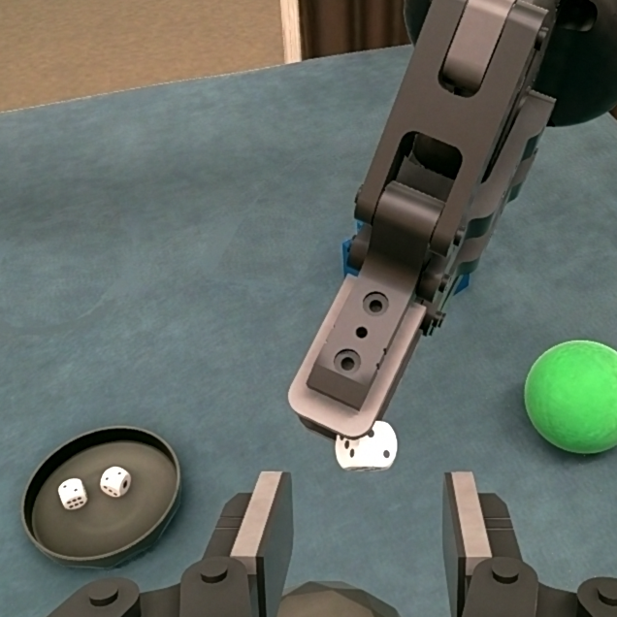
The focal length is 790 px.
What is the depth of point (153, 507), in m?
0.42
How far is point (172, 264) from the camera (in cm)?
57.8
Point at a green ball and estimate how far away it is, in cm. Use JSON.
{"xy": [599, 413], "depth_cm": 42.1}
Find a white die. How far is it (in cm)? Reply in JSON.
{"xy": [351, 455], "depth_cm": 19.5}
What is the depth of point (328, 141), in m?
0.70
